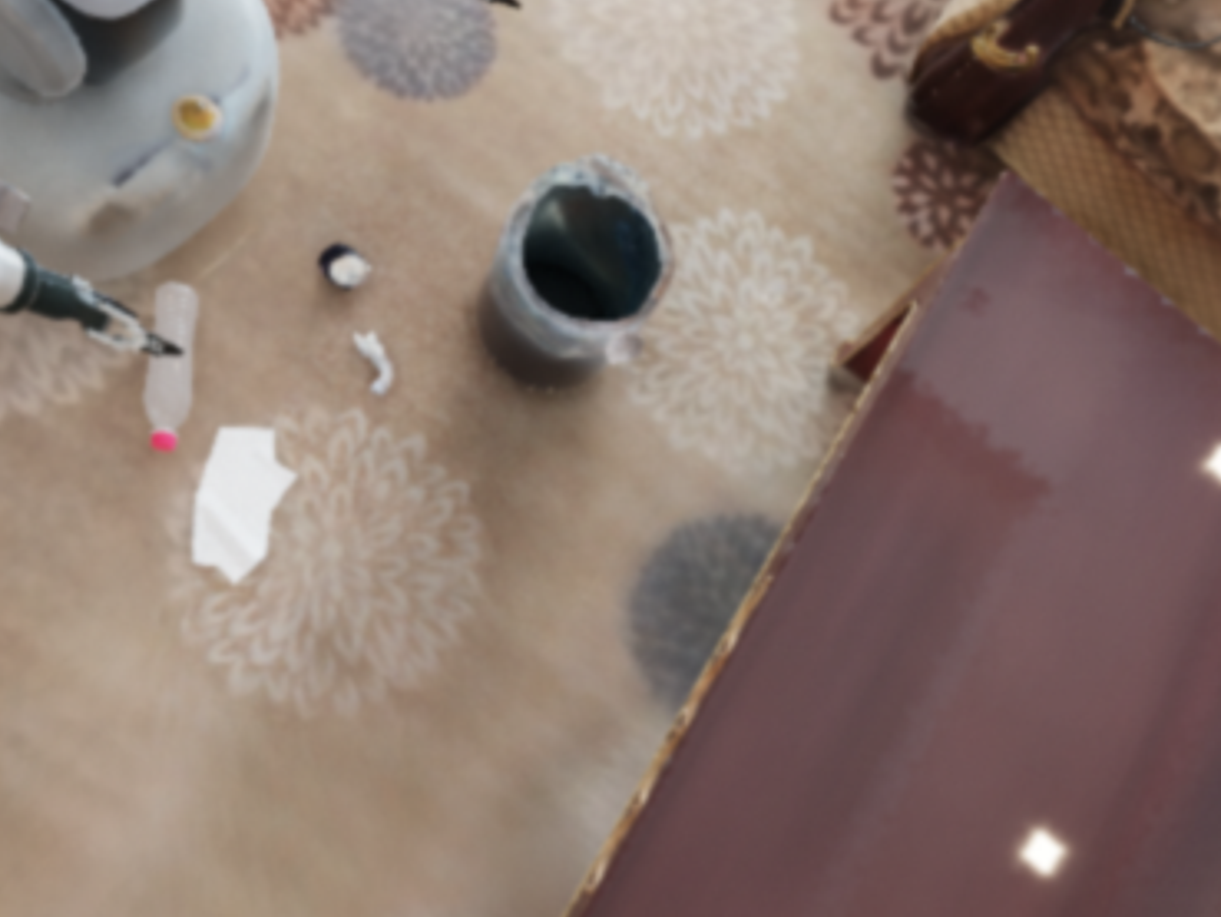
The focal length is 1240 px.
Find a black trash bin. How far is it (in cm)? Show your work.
Location: (514, 342)
Endpoints: (476, 307), (582, 385)
Apparent size = sqrt((582 - 476)**2 + (385 - 307)**2) = 132 px
True size ~ 19.4 cm
Depth = focal length * true size / apparent size = 1240 * 19.4 / 132 = 182.2 cm
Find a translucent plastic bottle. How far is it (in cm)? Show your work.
Location: (167, 405)
Endpoints: (163, 430), (181, 284)
Apparent size = sqrt((181 - 163)**2 + (430 - 284)**2) = 147 px
True size ~ 20.8 cm
Depth = focal length * true size / apparent size = 1240 * 20.8 / 147 = 175.5 cm
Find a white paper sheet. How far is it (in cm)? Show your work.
Location: (229, 521)
Endpoints: (216, 565), (265, 430)
Apparent size = sqrt((265 - 216)**2 + (565 - 430)**2) = 144 px
True size ~ 20.7 cm
Depth = focal length * true size / apparent size = 1240 * 20.7 / 144 = 178.2 cm
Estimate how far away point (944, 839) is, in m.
1.462
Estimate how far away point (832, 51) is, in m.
2.211
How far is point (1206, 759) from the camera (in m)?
1.605
